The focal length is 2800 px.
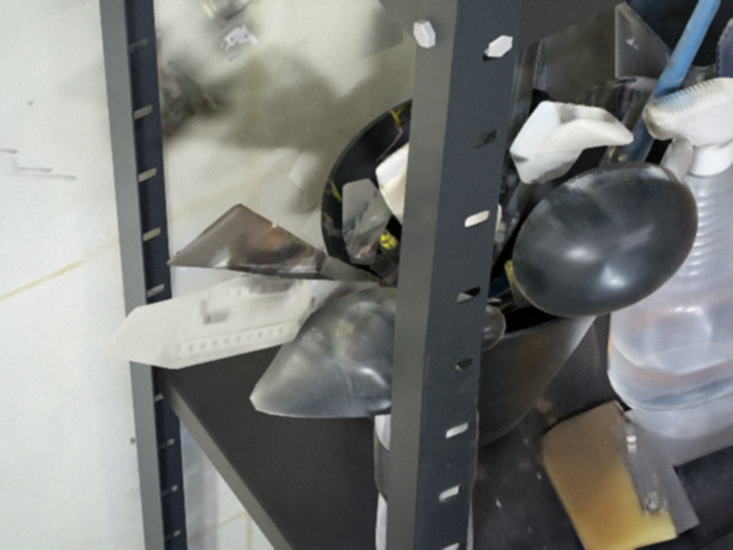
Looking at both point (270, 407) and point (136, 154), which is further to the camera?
point (136, 154)

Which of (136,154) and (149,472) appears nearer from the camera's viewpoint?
(136,154)

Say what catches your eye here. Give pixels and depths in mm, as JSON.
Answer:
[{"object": "spatula", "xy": [260, 245], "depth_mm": 1282}, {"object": "blue stick", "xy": [675, 71], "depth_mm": 1411}, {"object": "ladle", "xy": [613, 254], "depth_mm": 1312}]

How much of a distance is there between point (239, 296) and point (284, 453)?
286mm

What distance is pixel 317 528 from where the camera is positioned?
151.1 cm

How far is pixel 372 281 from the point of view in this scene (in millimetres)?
1415

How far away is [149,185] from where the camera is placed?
1.493 meters

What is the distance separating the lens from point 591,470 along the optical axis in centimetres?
153.5

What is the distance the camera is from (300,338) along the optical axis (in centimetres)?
131.9

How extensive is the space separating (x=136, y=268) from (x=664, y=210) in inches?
12.69

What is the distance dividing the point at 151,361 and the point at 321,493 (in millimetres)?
317

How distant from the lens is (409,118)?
4.879 ft

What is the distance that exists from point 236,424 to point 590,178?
318mm

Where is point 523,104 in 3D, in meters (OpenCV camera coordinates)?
(0.083, -0.090, 1.481)

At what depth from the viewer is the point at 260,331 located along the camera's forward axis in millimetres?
1293

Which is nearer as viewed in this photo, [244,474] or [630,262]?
[630,262]

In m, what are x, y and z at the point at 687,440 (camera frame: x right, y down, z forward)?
(0.178, 0.091, 1.548)

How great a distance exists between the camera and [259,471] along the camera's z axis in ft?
5.032
